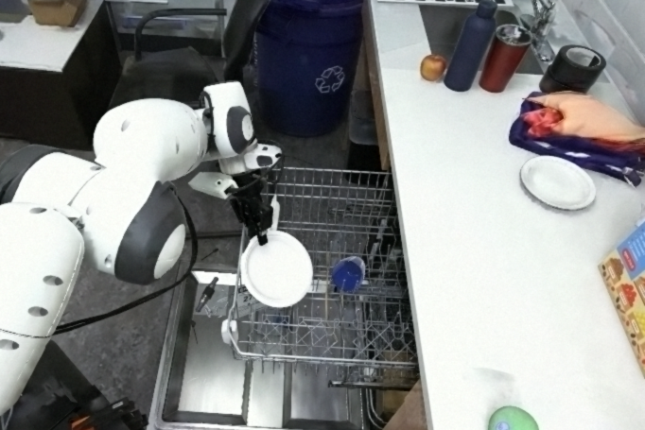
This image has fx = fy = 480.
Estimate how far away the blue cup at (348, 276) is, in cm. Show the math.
True size ≈ 8.4 cm
Opposite edges: (348, 257), (348, 291)
Size in pixels = 291 − 257 = 34 px
Depth = focal length × true size / size in pixels = 480 × 8.4 / 34 = 118.6 cm
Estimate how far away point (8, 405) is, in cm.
43.4
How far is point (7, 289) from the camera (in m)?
0.408
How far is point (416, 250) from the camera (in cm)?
92.8
